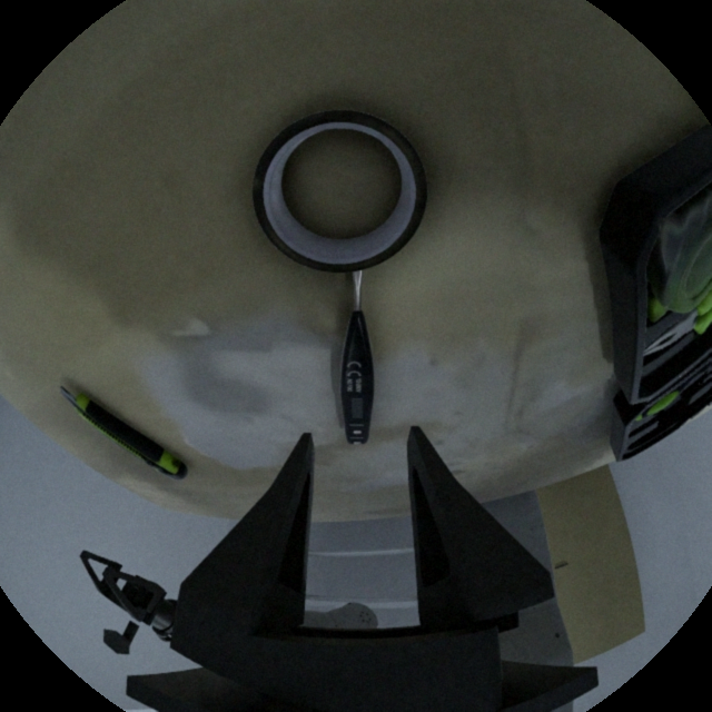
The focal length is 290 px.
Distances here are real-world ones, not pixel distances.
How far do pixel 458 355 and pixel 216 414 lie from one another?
0.524 ft

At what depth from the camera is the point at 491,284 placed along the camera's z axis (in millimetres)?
112

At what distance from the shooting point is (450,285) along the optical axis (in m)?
0.113

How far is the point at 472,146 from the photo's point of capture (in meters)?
0.073

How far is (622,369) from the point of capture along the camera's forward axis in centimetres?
12.0

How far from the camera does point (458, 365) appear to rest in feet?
0.484

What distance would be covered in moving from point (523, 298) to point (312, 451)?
0.372ft

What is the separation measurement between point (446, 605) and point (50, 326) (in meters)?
0.260

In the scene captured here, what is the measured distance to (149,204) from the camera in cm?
8.3

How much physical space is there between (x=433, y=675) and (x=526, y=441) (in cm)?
23.1

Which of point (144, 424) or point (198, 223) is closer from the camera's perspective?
point (198, 223)

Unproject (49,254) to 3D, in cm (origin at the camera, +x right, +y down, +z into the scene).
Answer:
(-16.5, -5.5, 8.7)

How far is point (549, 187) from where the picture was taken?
79 millimetres

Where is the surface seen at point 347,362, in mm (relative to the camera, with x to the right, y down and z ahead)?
(-4, 3, 128)

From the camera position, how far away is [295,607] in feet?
0.234

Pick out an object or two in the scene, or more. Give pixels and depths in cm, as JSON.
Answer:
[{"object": "black voltage tester pen", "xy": [352, 405], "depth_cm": 15.1}, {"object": "tape roll", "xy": [296, 236], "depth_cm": 8.8}]

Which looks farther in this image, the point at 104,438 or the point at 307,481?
the point at 104,438
